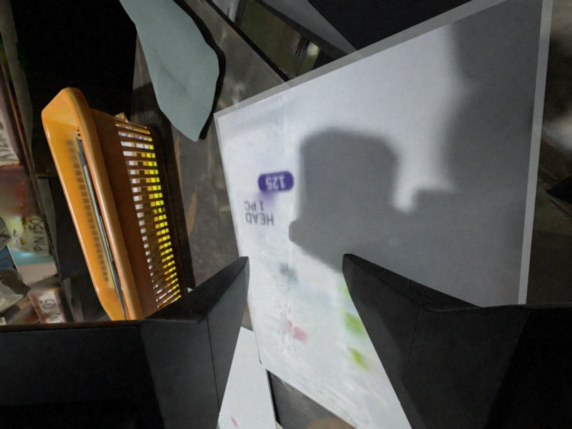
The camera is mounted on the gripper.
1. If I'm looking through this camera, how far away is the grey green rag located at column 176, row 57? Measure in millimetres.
144 millimetres.
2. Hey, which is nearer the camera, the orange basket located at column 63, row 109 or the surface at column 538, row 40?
the surface at column 538, row 40
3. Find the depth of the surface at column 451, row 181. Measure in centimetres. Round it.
8 centimetres from the camera.
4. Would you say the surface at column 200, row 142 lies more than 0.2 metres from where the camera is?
no
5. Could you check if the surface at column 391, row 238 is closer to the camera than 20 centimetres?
yes
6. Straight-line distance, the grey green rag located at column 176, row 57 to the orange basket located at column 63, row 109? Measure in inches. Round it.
Around 5 inches.
